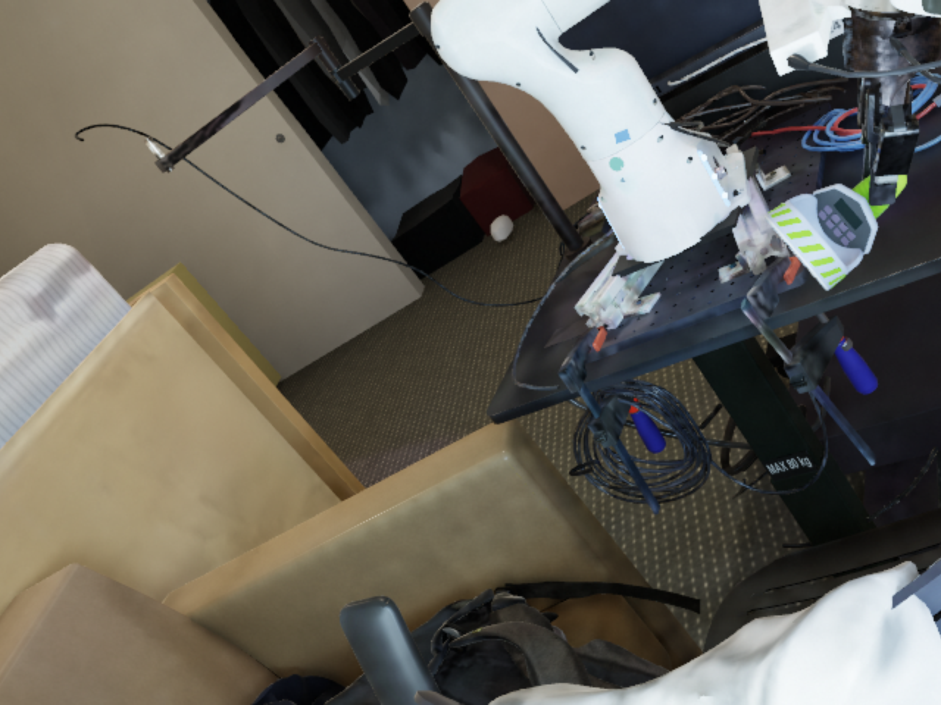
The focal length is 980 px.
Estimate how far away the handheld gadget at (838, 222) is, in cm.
89.4
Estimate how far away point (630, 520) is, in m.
2.107
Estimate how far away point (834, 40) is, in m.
1.402
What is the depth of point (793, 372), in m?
1.030
